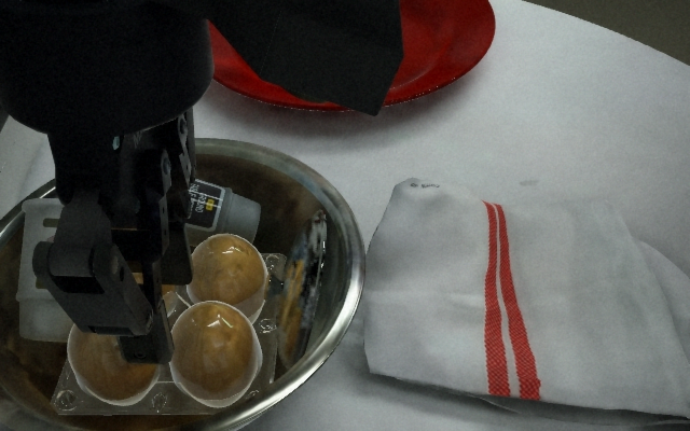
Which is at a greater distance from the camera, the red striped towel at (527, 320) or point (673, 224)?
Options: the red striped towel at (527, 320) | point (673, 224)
point (673, 224)
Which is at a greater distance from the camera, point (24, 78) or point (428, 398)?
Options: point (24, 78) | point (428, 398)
point (428, 398)
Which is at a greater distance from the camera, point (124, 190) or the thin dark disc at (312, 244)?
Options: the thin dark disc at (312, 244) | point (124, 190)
the thin dark disc at (312, 244)
